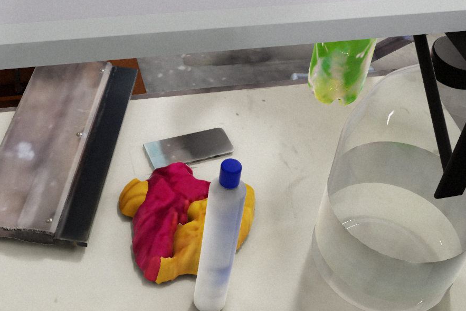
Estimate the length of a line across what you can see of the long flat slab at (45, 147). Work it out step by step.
Physical size ≈ 12.6 cm
Endpoints: (4, 135), (110, 166)
Size in pixels = √((110 - 4)² + (166 - 135)²) = 110 px
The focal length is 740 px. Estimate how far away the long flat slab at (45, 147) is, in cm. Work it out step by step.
Distance from the camera = focal length · physical size / size in pixels = 740 · 12.6 / 110 = 84.8 cm
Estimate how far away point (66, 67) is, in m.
0.95
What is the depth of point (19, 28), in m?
0.32
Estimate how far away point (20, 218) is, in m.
0.77
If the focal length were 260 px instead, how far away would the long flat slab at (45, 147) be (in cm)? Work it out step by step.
Distance from the camera = focal length · physical size / size in pixels = 260 · 12.6 / 110 = 29.8 cm
